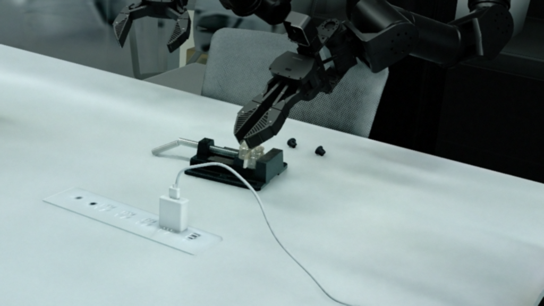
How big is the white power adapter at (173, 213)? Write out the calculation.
Actual size: about 5.2 cm
Edge pixels: (173, 230), (174, 198)
Apparent size = sqrt((174 - 173)^2 + (230 - 198)^2) = 32 px
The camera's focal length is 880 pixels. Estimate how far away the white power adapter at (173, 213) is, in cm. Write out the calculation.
Distance from the camera = focal length * actual size / apparent size = 880 * 5.2 / 32 = 143.0 cm
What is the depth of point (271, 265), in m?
1.285
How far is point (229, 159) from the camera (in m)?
1.592
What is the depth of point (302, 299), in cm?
120.1
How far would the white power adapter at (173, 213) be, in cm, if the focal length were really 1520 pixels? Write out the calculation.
Distance from the camera = focal length * actual size / apparent size = 1520 * 5.2 / 32 = 247.0 cm
